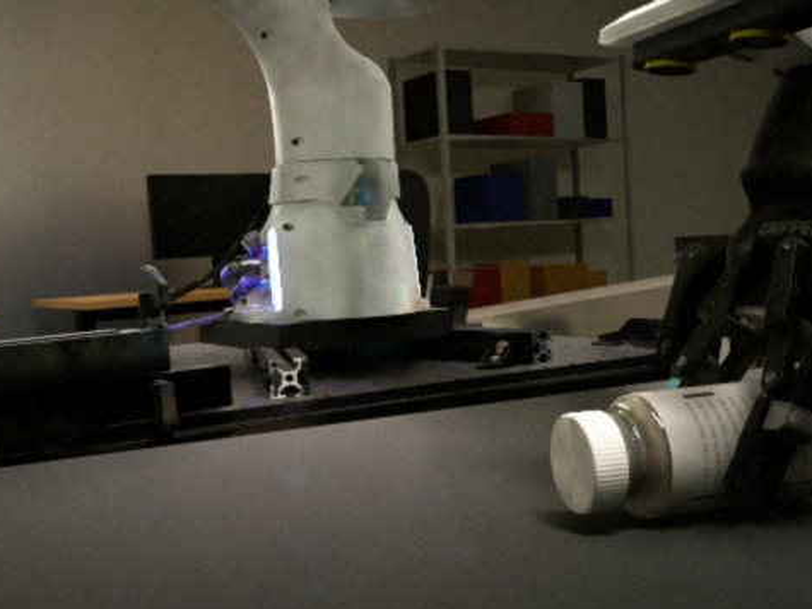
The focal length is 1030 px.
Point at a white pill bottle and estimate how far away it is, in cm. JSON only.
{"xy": [667, 471], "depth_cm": 39.4}
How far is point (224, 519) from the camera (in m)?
0.46
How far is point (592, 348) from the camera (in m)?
1.03
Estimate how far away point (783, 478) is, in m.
0.41
